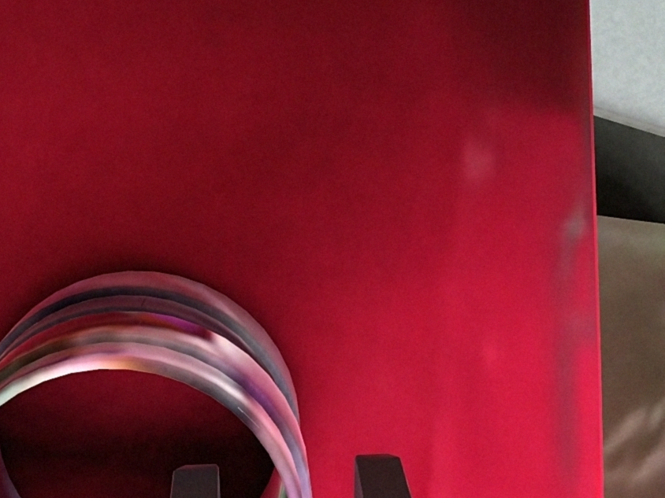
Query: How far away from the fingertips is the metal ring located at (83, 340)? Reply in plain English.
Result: Approximately 4.8 centimetres.
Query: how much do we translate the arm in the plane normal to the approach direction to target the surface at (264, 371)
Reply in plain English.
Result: Jog 0.4 centimetres to the left and 1.5 centimetres up.
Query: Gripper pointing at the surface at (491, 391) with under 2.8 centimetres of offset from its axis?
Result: No.
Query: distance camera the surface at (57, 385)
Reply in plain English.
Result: The surface at (57, 385) sits about 21.2 centimetres away.
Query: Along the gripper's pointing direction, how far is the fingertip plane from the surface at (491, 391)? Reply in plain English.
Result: The surface at (491, 391) is 3.7 centimetres ahead.
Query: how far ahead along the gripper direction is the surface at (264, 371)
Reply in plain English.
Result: Around 1.7 centimetres to go.
